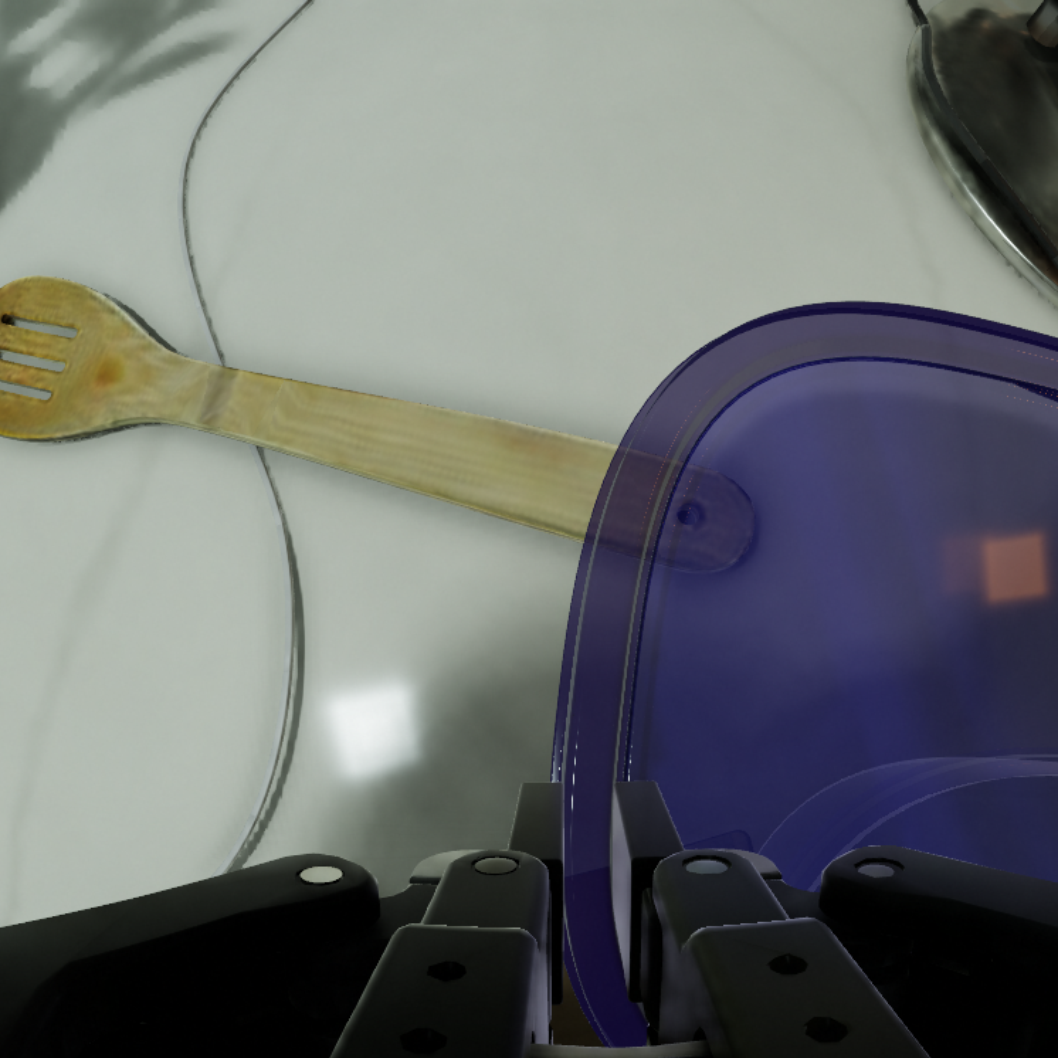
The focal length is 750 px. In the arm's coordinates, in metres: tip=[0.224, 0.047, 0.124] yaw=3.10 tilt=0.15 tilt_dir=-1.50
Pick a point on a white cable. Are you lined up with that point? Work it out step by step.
White cable: at (277, 745)
Spot straight below the gripper: (587, 780)
Offset right in the picture ≈ -0.086 m
Offset up in the picture ≈ 0.007 m
Picture right, in the arm's axes = (cos(yaw), sin(yaw)) = (cos(3.10), sin(3.10)) = (-0.999, 0.042)
Picture up, in the arm's axes = (-sin(yaw), cos(yaw)) = (-0.042, -0.999)
Move = offset right · picture right + offset up · picture up = -0.086 · (-0.999, 0.042) + 0.007 · (-0.042, -0.999) = (0.086, -0.011) m
New position = tip + move = (0.224, 0.047) + (0.086, -0.011) = (0.310, 0.036) m
Distance to move = √(0.086² + (-0.011)²) = 0.087 m
Lined up (within 0.02 m)? 0.087 ≥ 0.02, so no
